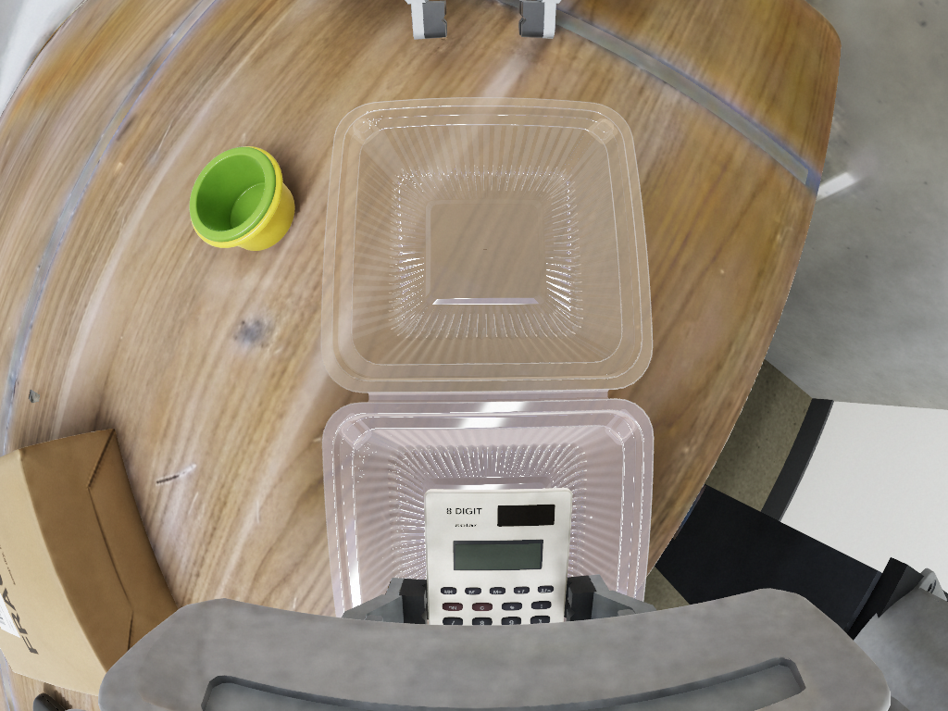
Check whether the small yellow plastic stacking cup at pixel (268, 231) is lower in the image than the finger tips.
no
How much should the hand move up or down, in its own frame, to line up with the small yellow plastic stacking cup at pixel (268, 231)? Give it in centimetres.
16.1 cm up
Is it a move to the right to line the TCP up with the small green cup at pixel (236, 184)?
no
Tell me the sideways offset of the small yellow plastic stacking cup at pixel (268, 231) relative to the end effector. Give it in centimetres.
11.5 cm to the left
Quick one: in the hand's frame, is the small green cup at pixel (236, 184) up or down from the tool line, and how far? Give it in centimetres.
19.3 cm up
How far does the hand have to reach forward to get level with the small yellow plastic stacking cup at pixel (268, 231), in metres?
0.040 m
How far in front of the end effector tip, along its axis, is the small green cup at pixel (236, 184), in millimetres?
44 mm
